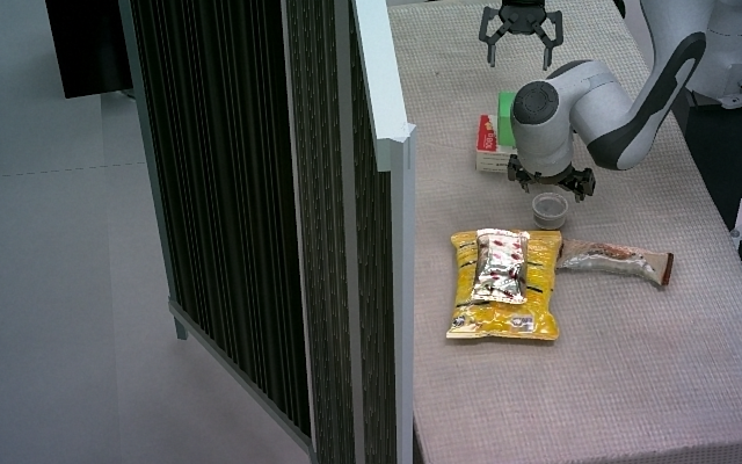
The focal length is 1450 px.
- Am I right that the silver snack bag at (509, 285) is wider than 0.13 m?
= no
